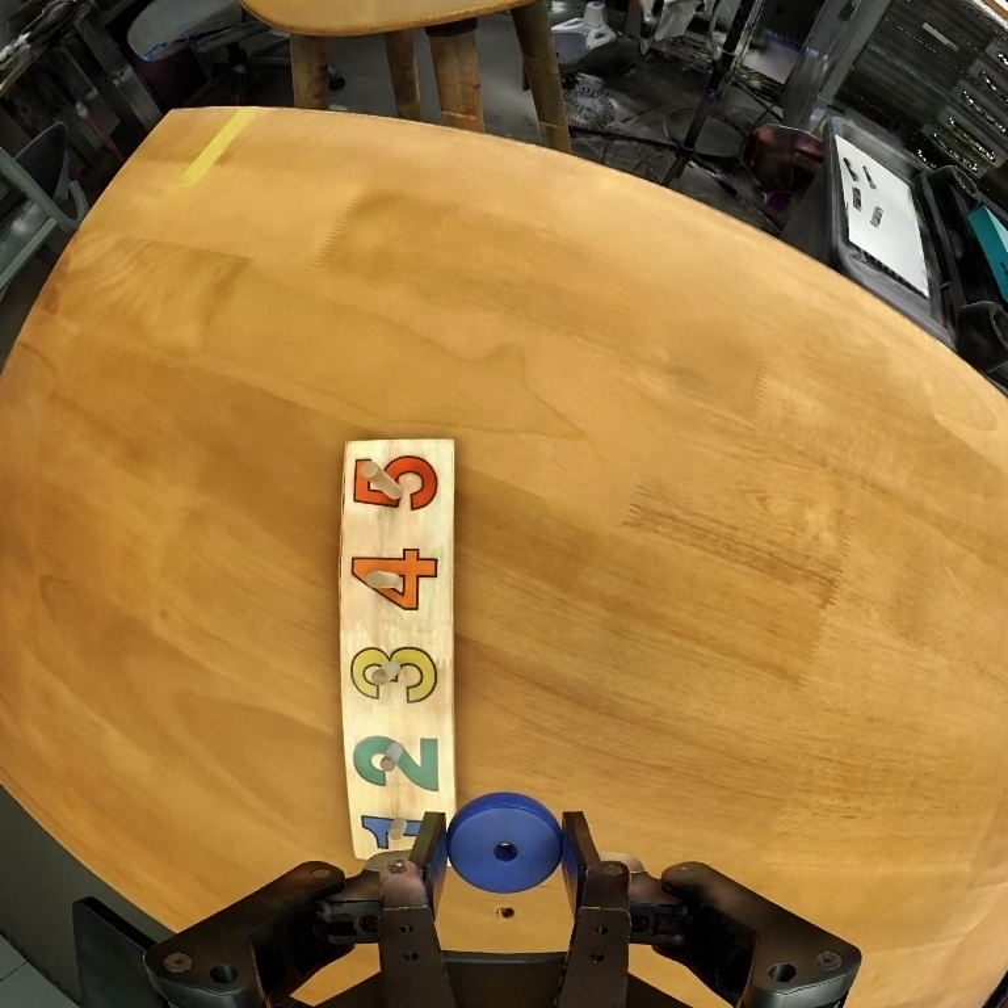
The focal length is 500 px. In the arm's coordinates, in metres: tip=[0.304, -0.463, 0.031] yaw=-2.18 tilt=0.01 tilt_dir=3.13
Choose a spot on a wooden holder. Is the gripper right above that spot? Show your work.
Wooden holder: at (414, 726)
Spot straight below the gripper: (503, 754)
Gap right in the picture ≈ -0.041 m
Gap up in the picture ≈ 0.017 m
Picture right, in the arm's axes = (cos(yaw), sin(yaw)) = (cos(-2.18), sin(-2.18)) = (-0.572, -0.820)
Picture up, in the arm's axes = (-sin(yaw), cos(yaw)) = (0.820, -0.572)
Move = gap right × picture right + gap up × picture up = -0.041 × (-0.572, -0.820) + 0.017 × (0.820, -0.572) = (0.037, 0.024) m
Goal = tip + move = (0.304, -0.463) + (0.037, 0.024) = (0.341, -0.439) m
Distance to move = √(0.037² + 0.024²) = 0.044 m
Lined up (within 0.02 m)? 0.044 ≥ 0.02, so no
